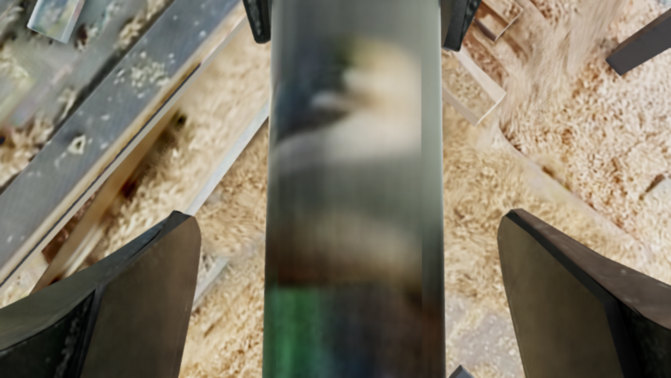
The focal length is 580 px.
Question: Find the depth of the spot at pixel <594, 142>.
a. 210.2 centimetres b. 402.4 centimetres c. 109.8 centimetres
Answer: c

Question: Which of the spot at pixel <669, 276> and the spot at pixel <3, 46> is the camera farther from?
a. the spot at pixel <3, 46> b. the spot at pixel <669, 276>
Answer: b

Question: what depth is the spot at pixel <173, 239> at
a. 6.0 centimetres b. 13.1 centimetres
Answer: b

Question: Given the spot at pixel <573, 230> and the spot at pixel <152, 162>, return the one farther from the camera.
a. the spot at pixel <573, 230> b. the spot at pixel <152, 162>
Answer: a

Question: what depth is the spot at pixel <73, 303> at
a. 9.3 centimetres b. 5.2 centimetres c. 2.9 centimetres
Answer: a

